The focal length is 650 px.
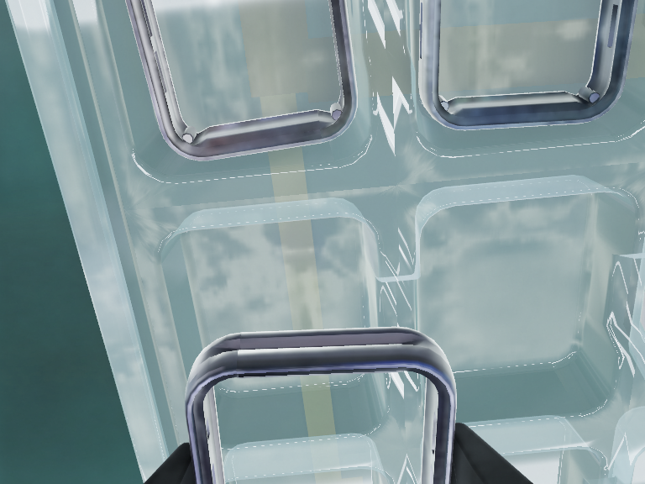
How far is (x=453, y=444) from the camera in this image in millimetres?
101

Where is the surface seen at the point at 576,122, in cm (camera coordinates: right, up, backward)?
(5.4, 2.5, -13.6)

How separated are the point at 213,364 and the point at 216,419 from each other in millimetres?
19

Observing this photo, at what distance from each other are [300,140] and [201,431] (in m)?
0.064

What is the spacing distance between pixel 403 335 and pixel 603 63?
0.081 m

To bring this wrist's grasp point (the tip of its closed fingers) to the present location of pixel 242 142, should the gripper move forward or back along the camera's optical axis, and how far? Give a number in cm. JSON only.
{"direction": "forward", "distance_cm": 2.5}

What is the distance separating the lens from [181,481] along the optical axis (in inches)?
3.71

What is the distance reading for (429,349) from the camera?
3.86 inches

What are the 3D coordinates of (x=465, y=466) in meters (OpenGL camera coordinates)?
(0.021, -0.033, -0.094)

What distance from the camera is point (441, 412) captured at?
10.0 centimetres

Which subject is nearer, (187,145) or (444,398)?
(444,398)

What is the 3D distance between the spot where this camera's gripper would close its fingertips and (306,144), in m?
0.064

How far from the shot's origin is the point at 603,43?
138 millimetres

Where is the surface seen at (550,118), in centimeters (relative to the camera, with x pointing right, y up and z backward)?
(4.8, 2.6, -13.7)

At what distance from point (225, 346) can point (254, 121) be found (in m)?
0.061

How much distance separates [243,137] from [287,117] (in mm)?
12

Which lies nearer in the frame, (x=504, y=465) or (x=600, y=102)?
(x=504, y=465)

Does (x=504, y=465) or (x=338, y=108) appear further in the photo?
(x=338, y=108)

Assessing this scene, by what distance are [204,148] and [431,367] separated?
0.070 metres

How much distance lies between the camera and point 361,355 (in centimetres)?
9.6

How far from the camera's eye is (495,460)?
0.298 feet

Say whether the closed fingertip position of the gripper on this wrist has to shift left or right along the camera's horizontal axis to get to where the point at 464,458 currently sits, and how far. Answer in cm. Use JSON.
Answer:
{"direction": "right", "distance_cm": 2.1}

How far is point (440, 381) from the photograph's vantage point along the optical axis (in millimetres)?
97

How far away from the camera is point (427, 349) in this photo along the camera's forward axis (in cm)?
9.8

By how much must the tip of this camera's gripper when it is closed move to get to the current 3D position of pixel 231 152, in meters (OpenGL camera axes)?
(-0.019, 0.057, -0.025)
